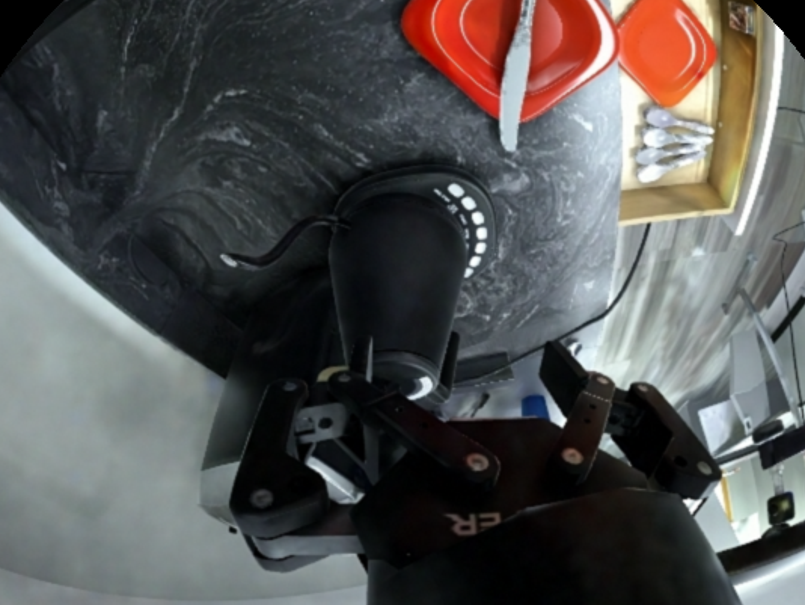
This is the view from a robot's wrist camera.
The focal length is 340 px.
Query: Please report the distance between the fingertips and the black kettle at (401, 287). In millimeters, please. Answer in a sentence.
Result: The separation between the fingertips and the black kettle at (401, 287) measures 102 mm.
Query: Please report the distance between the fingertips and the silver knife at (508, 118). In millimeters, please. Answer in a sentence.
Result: The separation between the fingertips and the silver knife at (508, 118) measures 218 mm.
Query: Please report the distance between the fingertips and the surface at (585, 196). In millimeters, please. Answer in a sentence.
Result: The separation between the fingertips and the surface at (585, 196) measures 283 mm.
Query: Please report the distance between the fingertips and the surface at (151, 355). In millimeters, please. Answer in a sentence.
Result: The separation between the fingertips and the surface at (151, 355) measures 434 mm.
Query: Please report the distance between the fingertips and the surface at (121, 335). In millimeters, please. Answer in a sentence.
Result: The separation between the fingertips and the surface at (121, 335) measures 433 mm.
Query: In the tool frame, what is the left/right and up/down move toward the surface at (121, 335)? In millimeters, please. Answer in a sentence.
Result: The sideways and vertical offset from the gripper's axis to the surface at (121, 335) is 398 mm to the left and 56 mm down.
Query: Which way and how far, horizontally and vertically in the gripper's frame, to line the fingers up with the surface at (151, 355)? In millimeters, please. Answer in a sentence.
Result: The sideways and vertical offset from the gripper's axis to the surface at (151, 355) is 378 mm to the left and 100 mm down.
